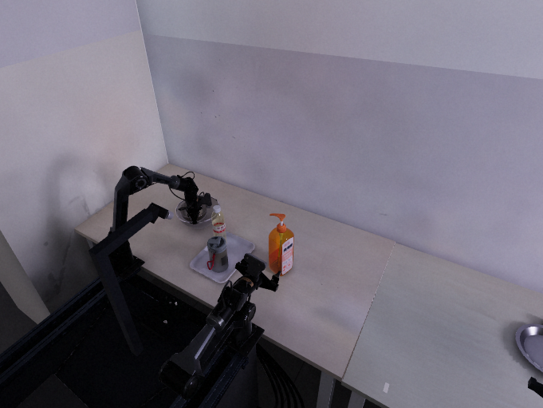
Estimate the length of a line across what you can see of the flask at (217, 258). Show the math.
True size ≈ 15.5 cm
Edges: (217, 236), (217, 272)
Size in the image = 272 - 236 = 36 px
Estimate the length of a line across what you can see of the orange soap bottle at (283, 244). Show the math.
True size ≈ 10.2 cm
Edges: (268, 244), (294, 244)
Size in the image = 294 - 268 = 26 px
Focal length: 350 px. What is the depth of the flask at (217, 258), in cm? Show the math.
Distance = focal length * true size / size in the image = 350 * 15.5 / 36 = 150.7 cm
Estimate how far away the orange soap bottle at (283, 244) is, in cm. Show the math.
Distance = focal length * true size / size in the image = 350 * 10.2 / 26 = 137.3 cm
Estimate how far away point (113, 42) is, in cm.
164.5
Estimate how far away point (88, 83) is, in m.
1.588
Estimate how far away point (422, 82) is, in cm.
117.9
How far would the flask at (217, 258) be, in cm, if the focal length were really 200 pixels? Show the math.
Distance = focal length * true size / size in the image = 200 * 15.5 / 36 = 86.1 cm
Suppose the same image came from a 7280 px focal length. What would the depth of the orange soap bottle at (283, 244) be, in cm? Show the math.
Distance = focal length * true size / size in the image = 7280 * 10.2 / 26 = 2856.0 cm
